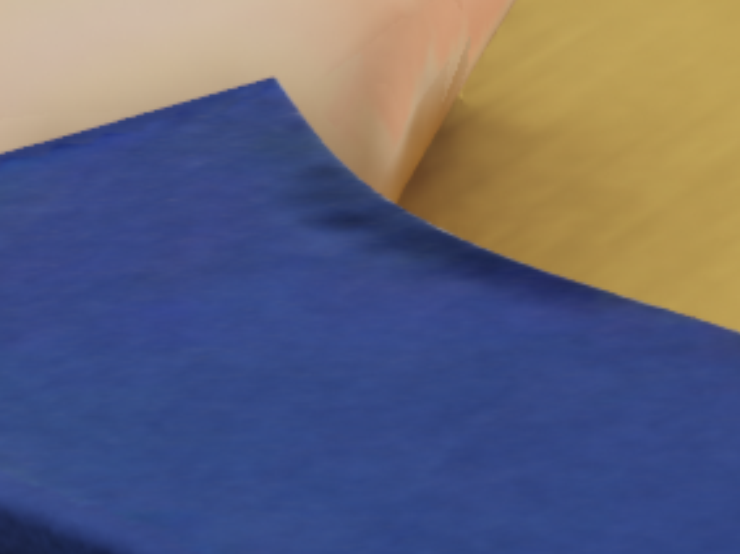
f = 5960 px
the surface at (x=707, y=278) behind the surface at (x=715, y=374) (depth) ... 111 millimetres
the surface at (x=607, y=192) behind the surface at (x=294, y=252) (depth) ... 102 millimetres
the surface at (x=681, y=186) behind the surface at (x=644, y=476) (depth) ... 144 millimetres
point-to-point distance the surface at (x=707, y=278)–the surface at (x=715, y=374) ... 111 millimetres
